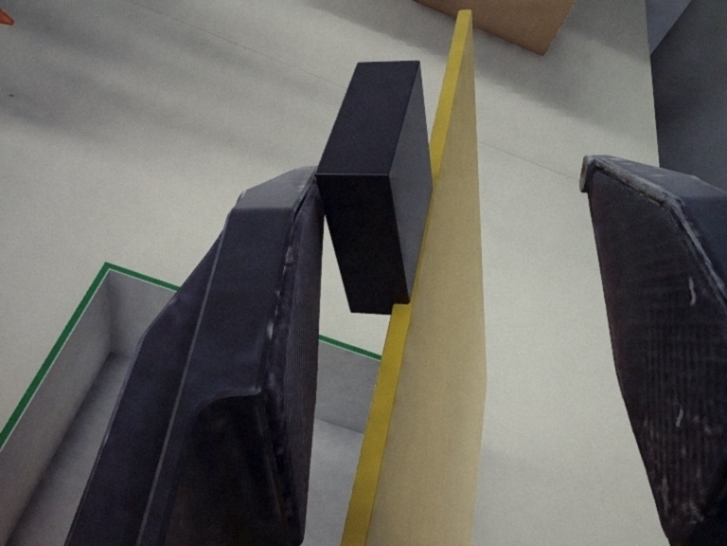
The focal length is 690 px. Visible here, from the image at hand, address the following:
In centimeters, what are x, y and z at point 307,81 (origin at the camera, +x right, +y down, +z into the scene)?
(-3.7, -12.5, 45.1)

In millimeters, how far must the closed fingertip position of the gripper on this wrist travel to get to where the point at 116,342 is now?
222

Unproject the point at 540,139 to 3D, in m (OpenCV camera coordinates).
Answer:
(0.125, -0.094, 0.486)

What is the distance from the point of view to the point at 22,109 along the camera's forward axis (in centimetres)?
36.9

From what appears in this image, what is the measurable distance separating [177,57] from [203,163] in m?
0.092

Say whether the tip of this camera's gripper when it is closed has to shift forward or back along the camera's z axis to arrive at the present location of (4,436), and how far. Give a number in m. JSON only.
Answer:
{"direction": "forward", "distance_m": 0.101}

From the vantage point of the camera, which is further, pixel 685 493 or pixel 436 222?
pixel 436 222

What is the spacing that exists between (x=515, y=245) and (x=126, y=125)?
235 mm

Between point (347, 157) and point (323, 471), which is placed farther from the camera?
point (323, 471)

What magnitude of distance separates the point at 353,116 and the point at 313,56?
0.401m

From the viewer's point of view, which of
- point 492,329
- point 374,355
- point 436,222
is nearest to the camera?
point 436,222

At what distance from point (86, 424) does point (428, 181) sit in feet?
0.703

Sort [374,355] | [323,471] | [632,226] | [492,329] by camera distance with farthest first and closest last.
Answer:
[492,329], [323,471], [374,355], [632,226]

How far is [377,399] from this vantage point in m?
0.089

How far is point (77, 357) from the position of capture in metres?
0.247

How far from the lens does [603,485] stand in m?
0.329

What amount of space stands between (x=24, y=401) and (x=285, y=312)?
182mm

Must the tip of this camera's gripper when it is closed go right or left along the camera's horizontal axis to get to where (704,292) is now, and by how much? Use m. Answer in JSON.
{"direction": "right", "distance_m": 0.018}

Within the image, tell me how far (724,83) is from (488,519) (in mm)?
466

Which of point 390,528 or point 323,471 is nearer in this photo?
point 390,528

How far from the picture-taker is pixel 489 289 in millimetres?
386

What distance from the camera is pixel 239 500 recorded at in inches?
2.55

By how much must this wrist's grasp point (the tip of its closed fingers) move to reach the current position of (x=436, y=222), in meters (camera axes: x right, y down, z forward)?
(-0.001, 0.005, 0.015)

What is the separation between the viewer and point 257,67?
17.56 inches

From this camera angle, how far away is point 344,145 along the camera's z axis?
8.7 centimetres

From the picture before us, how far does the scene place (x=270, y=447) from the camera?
0.061 m

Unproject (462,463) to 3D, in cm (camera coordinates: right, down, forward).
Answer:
(2.6, 5.0, 18.2)
